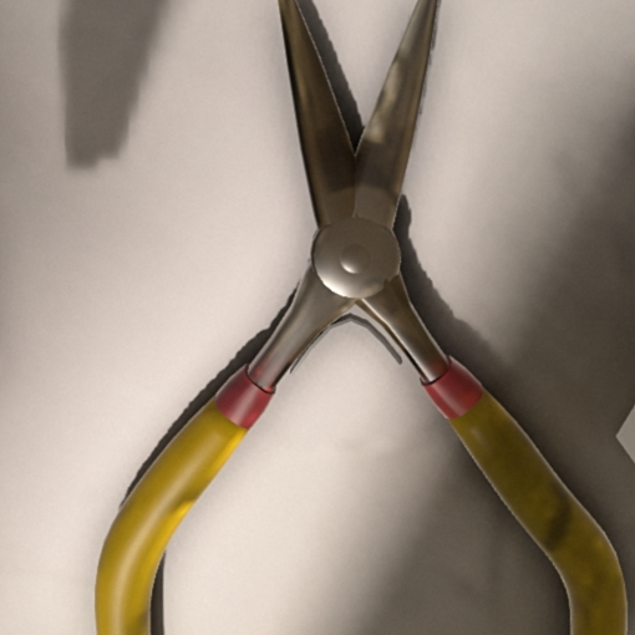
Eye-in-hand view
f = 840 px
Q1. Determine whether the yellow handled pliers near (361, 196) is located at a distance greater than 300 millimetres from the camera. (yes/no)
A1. no

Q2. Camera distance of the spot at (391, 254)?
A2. 123 millimetres

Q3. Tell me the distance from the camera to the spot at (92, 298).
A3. 134 millimetres

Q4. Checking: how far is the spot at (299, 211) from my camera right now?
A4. 129 millimetres

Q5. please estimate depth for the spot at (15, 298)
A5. 134 millimetres

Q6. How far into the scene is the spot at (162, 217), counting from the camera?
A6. 130 millimetres

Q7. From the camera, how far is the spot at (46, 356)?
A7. 137 millimetres

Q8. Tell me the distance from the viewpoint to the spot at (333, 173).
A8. 120 millimetres

